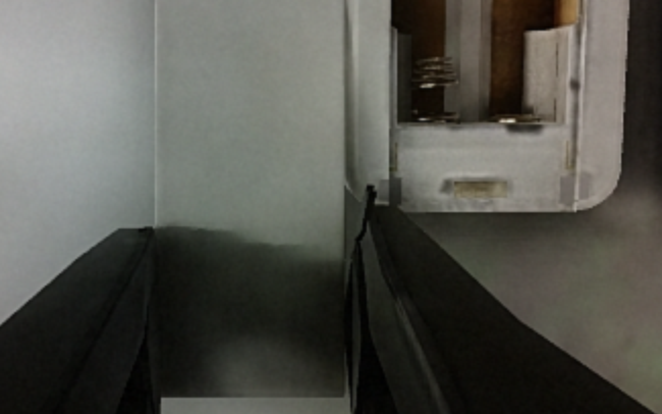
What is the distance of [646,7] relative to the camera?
12.2cm

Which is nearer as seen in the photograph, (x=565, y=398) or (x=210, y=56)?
(x=565, y=398)

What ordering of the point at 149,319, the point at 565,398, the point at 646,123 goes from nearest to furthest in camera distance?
the point at 565,398, the point at 149,319, the point at 646,123

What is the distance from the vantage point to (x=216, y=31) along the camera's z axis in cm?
9.8

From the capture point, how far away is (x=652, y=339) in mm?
129

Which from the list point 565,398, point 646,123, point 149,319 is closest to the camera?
point 565,398

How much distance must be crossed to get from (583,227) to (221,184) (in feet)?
0.196

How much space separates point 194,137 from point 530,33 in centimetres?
4.9

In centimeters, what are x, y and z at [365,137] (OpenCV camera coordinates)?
(0.4, -0.9, 10.3)

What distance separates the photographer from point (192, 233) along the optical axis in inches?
3.86

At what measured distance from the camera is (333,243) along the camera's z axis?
0.327ft

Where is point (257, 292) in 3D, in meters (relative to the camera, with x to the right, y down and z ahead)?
(-0.009, 0.011, 0.099)

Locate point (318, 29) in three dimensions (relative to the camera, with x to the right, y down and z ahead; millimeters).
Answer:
(-2, -22, 100)

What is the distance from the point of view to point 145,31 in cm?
12.2

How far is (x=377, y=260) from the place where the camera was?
76mm

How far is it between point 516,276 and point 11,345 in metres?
0.087

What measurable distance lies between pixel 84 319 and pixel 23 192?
2.74 inches

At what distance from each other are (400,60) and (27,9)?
0.060 m

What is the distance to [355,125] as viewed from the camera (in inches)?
4.03

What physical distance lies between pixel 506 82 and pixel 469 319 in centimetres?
5.9

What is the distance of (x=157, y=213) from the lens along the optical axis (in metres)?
0.098

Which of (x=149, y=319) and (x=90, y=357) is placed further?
(x=149, y=319)

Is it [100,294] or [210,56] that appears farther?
[210,56]
